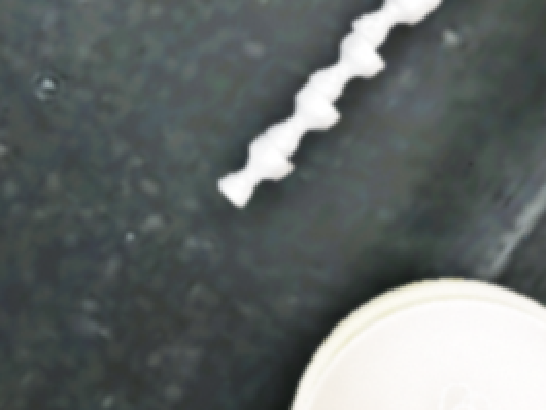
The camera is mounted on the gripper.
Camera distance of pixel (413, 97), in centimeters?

23.3 centimeters

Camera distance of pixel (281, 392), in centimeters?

23.8 centimeters

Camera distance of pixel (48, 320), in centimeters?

24.2 centimeters

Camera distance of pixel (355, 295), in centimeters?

23.6 centimeters

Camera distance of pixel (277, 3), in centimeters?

23.5 centimeters

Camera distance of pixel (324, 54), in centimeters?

23.4 centimeters

